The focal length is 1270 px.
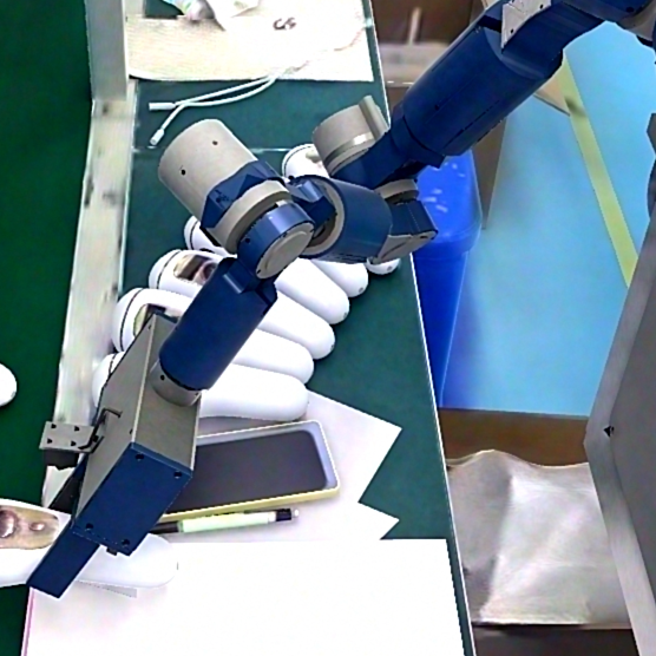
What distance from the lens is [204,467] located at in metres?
1.082

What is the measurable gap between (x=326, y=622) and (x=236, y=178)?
39.5 cm

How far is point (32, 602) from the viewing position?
0.986 metres

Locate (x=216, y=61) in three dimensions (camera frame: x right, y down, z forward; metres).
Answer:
(-0.137, -0.326, 1.548)

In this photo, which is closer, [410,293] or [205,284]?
[205,284]

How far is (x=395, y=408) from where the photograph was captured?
1.159 metres

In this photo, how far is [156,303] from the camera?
1149mm

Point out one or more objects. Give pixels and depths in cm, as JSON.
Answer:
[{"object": "white cord", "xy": [189, 103], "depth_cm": 147.6}, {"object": "beige sheet", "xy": [164, 51], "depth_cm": 155.5}]

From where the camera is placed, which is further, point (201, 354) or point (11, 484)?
point (11, 484)

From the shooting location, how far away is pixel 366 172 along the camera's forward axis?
102.5 cm

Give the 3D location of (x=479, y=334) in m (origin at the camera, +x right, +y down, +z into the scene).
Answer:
(0.277, 0.012, 2.317)

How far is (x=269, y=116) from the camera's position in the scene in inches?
58.12

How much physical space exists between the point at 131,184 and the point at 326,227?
54.1 cm

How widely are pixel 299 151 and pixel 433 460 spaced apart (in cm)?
40.2

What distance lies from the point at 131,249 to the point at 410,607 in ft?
1.620

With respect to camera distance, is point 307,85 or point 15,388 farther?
point 307,85

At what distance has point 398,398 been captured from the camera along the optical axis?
1.169 meters

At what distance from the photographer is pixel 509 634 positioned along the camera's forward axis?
4.351 ft
